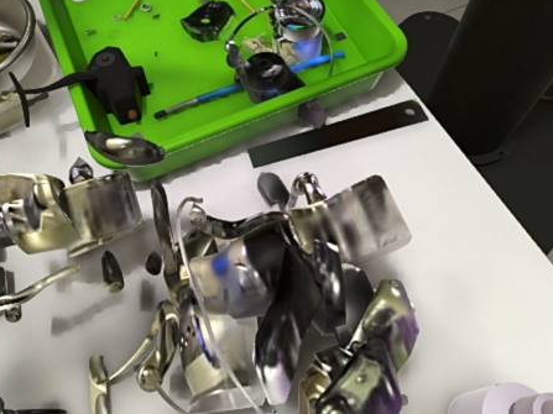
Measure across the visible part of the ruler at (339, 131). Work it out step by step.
Physical size ≈ 16.5 cm
Opposite edges: (249, 158), (423, 108)
Size in pixels = √((423 - 249)² + (158 - 108)²) = 181 px
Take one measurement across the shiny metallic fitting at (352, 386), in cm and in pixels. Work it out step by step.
Physical size ≈ 4.8 cm
Opposite edges: (308, 367), (402, 408)
Size in pixels = √((402 - 308)² + (408 - 367)²) = 103 px
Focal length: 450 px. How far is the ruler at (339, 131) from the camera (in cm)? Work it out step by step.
Depth = focal length · physical size / size in pixels = 450 · 16.5 / 181 = 41.0 cm
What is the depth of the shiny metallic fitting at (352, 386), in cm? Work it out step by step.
Depth = focal length · physical size / size in pixels = 450 · 4.8 / 103 = 21.0 cm
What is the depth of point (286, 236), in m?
0.248
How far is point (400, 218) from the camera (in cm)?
24.6
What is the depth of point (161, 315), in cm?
28.6
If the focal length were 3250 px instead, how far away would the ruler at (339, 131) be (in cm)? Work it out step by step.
Depth = focal length · physical size / size in pixels = 3250 · 16.5 / 181 = 296.3 cm
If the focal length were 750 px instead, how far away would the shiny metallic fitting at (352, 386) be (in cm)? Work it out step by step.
Depth = focal length · physical size / size in pixels = 750 · 4.8 / 103 = 35.0 cm
